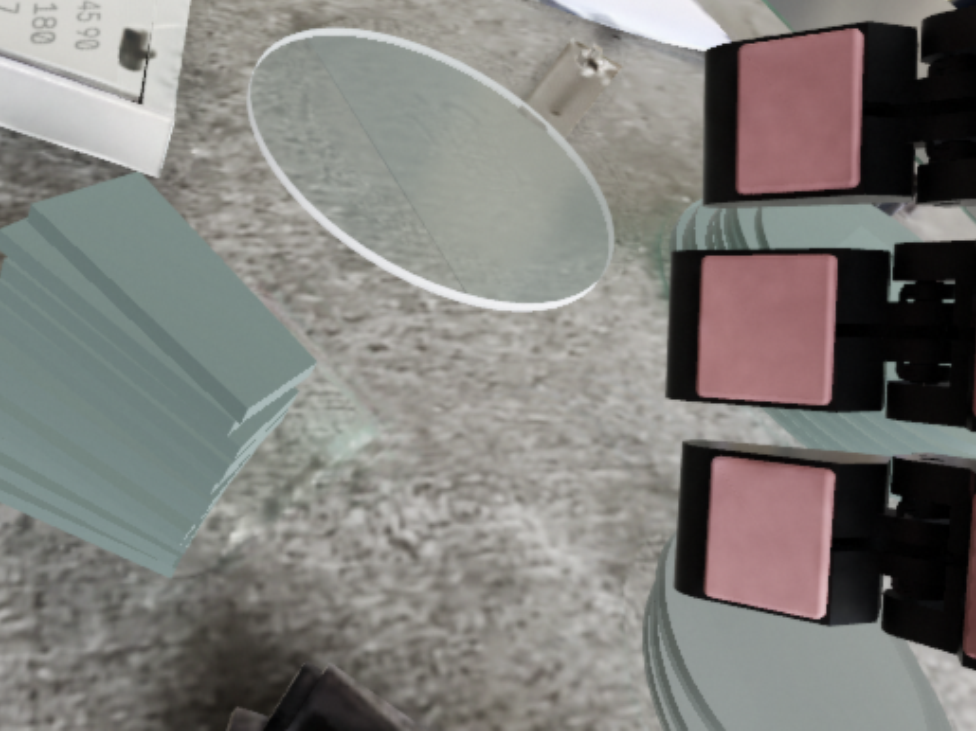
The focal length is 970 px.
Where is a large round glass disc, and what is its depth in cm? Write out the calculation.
Location: (412, 180)
Endpoints: (255, 65), (604, 274)
Apparent size = sqrt((604 - 255)**2 + (274 - 65)**2) = 407 px
Actual size ~ 16.8 cm
Distance from the camera = focal length * actual size / apparent size = 970 * 16.8 / 407 = 40.0 cm
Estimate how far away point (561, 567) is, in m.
0.29
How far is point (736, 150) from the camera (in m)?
0.16
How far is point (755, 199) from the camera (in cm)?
15.6
